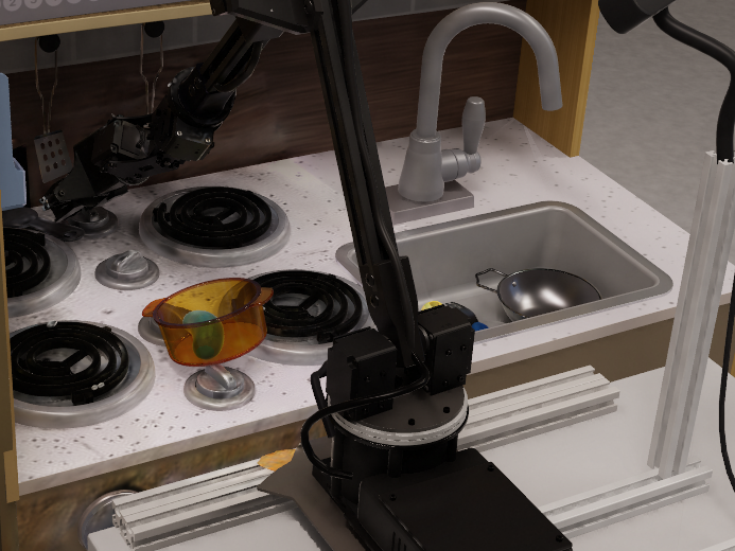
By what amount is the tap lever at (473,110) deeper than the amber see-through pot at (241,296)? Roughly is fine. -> 0.2 m.
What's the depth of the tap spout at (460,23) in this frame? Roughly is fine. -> 1.4 m.
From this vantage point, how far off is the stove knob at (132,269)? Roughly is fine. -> 1.4 m.
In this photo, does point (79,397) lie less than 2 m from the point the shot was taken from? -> Yes.
